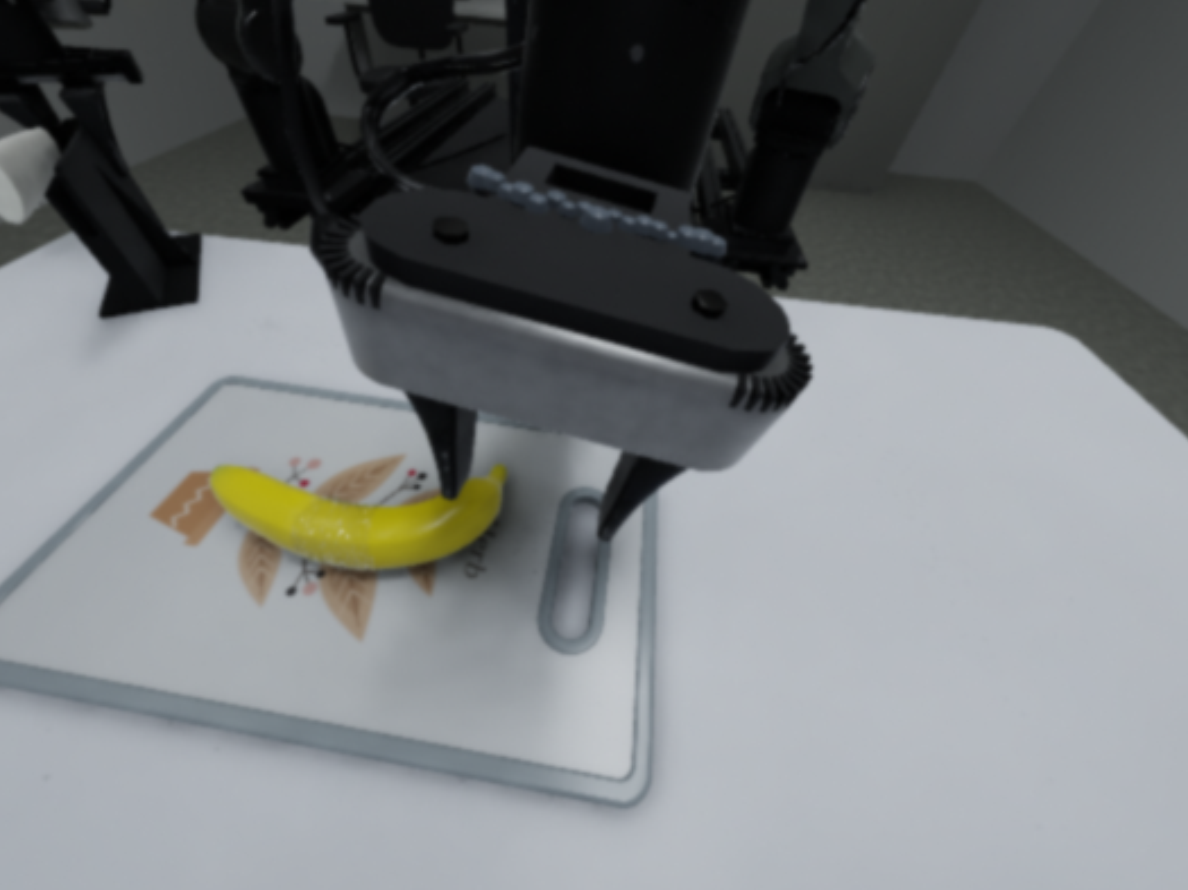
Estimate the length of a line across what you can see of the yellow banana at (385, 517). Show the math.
Actual size ≈ 15.0 cm
Edges: (233, 517), (495, 517)
Size in the image = 495 − 233 = 262 px
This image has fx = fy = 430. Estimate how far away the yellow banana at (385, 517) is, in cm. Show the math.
Distance = focal length × actual size ÷ size in the image = 430 × 15.0 ÷ 262 = 24.6 cm
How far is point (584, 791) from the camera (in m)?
0.195
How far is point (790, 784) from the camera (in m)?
0.211
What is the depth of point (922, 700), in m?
0.238
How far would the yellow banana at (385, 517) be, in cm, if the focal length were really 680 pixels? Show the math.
Distance = focal length × actual size ÷ size in the image = 680 × 15.0 ÷ 262 = 38.9 cm
